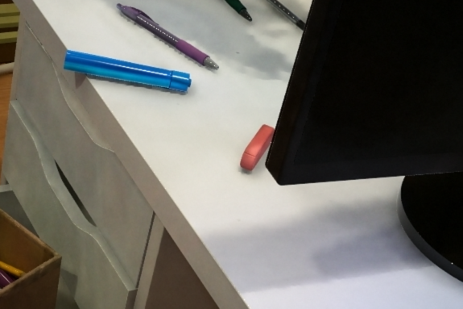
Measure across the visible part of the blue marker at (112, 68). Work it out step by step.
True size ~ 10.0 cm
Edge pixels: (65, 59), (171, 79)
Size in pixels = sqrt((171 - 65)**2 + (79 - 59)**2) = 108 px
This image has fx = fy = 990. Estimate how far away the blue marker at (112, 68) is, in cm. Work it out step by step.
Depth = focal length * true size / size in pixels = 990 * 10.0 / 108 = 91.7 cm
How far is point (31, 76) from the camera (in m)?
1.092
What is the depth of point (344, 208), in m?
0.840
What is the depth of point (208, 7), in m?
1.099
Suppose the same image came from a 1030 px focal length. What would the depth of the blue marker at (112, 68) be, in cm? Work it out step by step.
Depth = focal length * true size / size in pixels = 1030 * 10.0 / 108 = 95.4 cm
